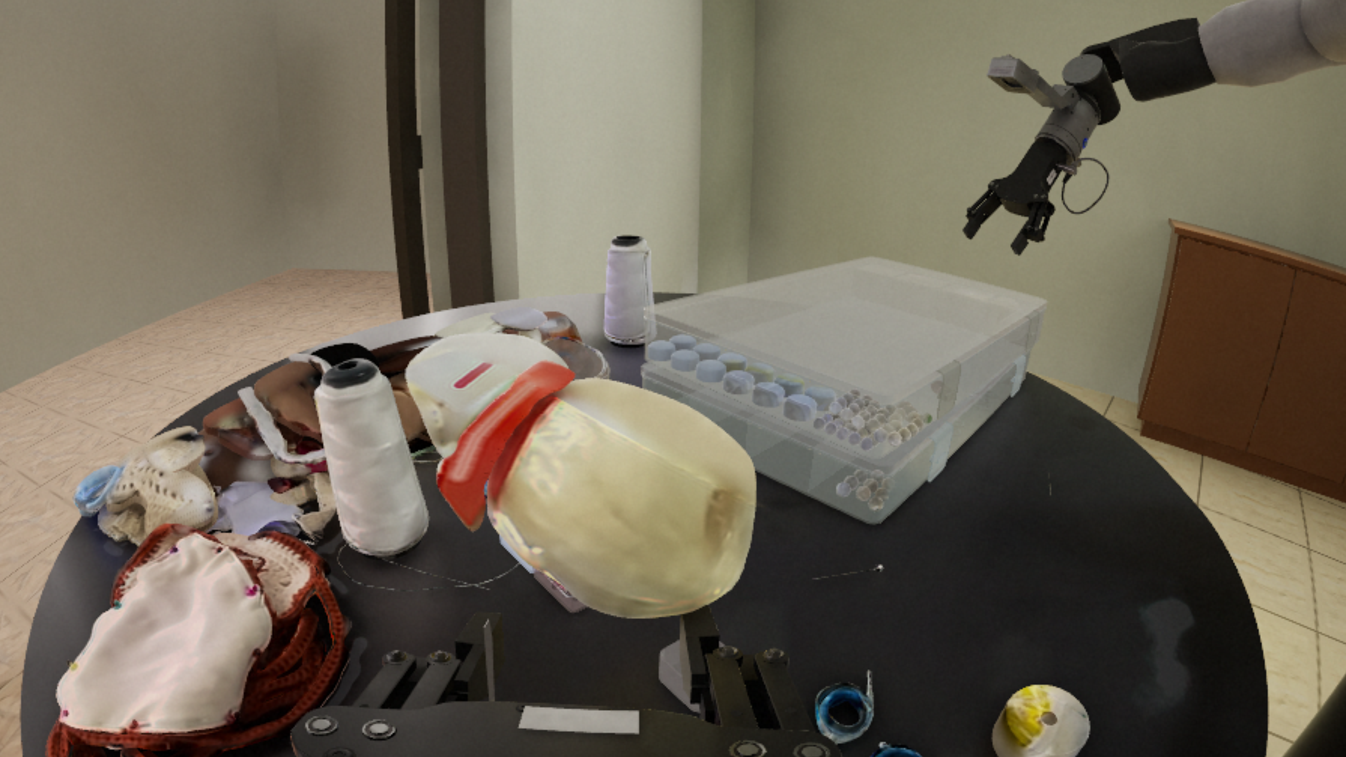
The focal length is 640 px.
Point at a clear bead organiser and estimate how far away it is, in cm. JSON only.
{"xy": [894, 373], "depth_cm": 36.6}
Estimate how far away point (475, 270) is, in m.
1.183
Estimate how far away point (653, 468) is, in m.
0.156
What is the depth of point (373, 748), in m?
0.081
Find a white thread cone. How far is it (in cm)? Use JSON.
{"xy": [632, 268], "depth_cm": 62.3}
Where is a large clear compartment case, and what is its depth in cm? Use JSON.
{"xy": [827, 479], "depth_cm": 38.1}
